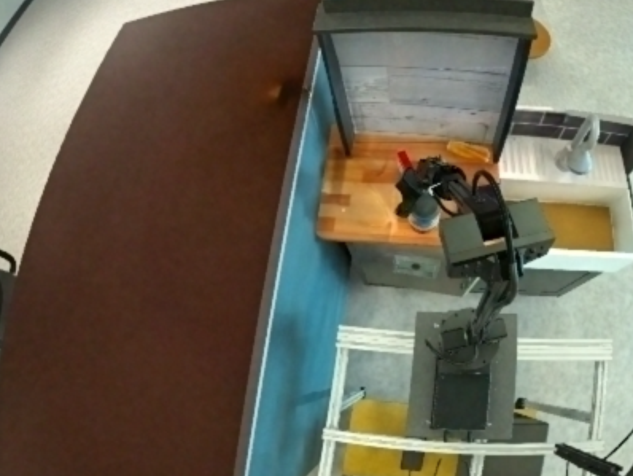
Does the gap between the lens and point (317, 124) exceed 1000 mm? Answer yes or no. No
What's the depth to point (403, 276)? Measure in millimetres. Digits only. 1096
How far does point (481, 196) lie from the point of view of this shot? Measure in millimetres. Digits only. 378
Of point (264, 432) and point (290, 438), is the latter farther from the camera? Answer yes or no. Yes
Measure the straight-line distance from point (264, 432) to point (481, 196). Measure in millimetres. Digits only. 506
